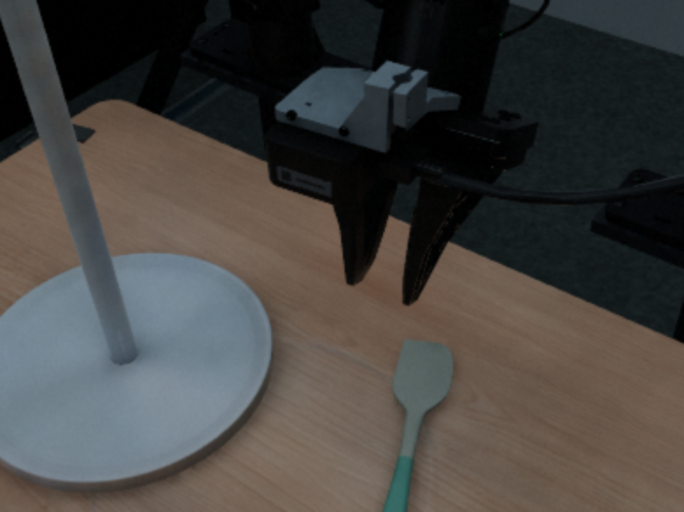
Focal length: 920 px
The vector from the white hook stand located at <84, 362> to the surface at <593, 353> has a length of 35.8 centimeters.
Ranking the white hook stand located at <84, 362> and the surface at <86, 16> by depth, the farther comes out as the surface at <86, 16>.
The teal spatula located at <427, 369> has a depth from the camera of 63.7 centimeters.
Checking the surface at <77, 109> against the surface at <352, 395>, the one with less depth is the surface at <352, 395>.
